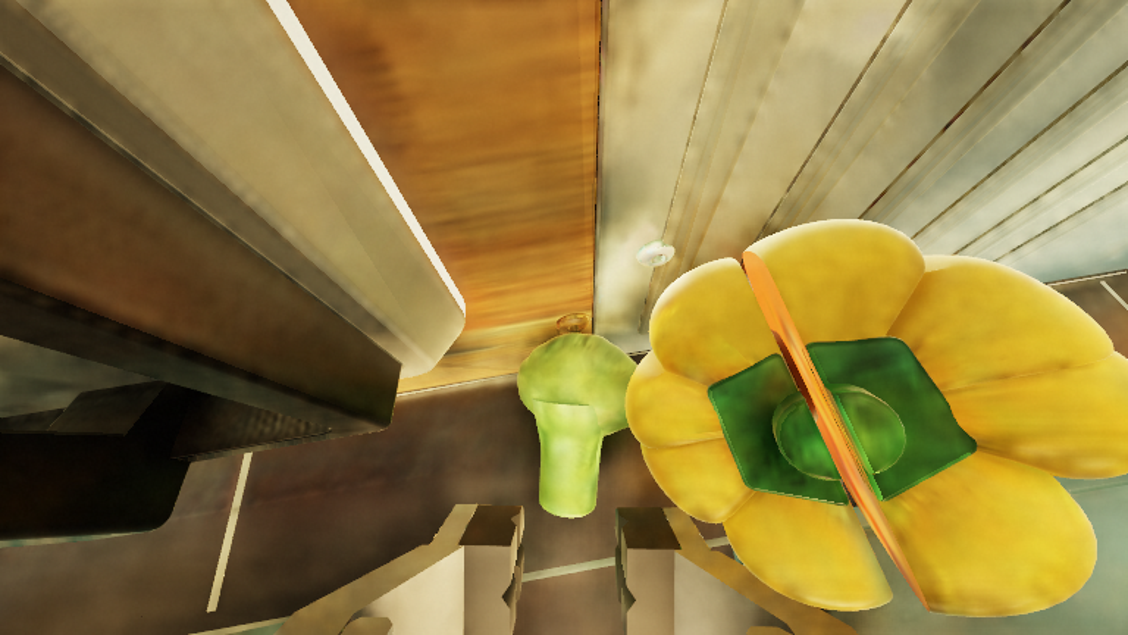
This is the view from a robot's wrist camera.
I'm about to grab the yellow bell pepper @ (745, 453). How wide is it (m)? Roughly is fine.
0.02 m wide.
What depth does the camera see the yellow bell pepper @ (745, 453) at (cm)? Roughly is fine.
Depth: 4 cm.
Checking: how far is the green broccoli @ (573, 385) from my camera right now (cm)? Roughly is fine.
Maybe 8 cm.
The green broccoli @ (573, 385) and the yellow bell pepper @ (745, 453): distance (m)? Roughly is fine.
roughly 0.04 m
